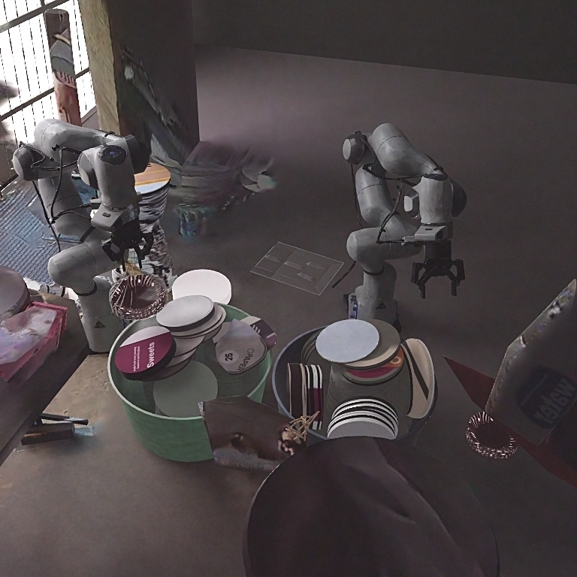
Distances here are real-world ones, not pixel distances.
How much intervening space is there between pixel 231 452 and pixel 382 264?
2.961 feet

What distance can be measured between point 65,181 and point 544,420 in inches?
64.56

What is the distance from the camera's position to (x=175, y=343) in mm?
1909

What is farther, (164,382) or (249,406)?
(164,382)

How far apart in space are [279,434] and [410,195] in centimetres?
77.9

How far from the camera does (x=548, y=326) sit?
74.9 cm

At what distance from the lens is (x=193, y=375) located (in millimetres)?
1874

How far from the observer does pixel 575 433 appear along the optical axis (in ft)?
2.73

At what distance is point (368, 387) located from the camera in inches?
70.58

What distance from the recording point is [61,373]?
54.33 inches

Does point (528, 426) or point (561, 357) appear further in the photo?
point (528, 426)

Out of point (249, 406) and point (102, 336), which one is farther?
point (102, 336)

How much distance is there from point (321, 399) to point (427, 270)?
0.47 meters

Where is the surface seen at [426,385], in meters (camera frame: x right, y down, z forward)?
(0.378, 0.264, 1.824)

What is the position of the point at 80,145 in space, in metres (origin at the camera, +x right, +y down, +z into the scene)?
(-0.565, -0.389, 1.810)

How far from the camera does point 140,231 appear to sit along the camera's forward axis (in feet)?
5.72

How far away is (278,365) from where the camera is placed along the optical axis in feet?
6.31
